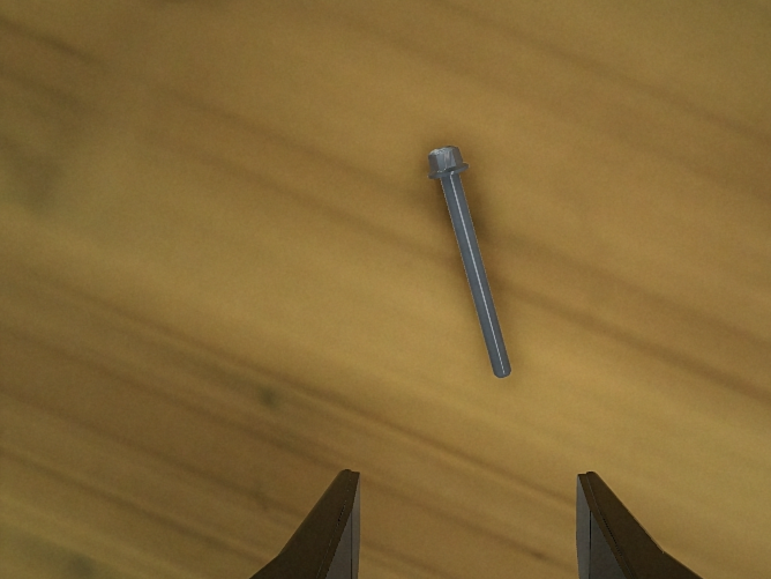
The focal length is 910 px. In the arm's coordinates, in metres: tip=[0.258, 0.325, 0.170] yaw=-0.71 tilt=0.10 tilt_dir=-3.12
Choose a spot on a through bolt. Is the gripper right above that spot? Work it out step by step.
Through bolt: at (443, 163)
Going straight down, the gripper lands at: (488, 353)
Gap right in the picture ≈ -0.011 m
Gap up in the picture ≈ 0.050 m
Picture right, in the arm's axes = (cos(yaw), sin(yaw)) = (cos(-0.71), sin(-0.71)) = (0.758, -0.652)
Picture up, in the arm's axes = (-sin(yaw), cos(yaw)) = (0.652, 0.758)
Move = gap right × picture right + gap up × picture up = -0.011 × (0.758, -0.652) + 0.050 × (0.652, 0.758) = (0.024, 0.045) m
Goal = tip + move = (0.258, 0.325) + (0.024, 0.045) = (0.282, 0.370) m
Length of the move = √(0.024² + 0.045²) = 0.051 m
Lined up (within 0.02 m)? 0.051 ≥ 0.02, so no
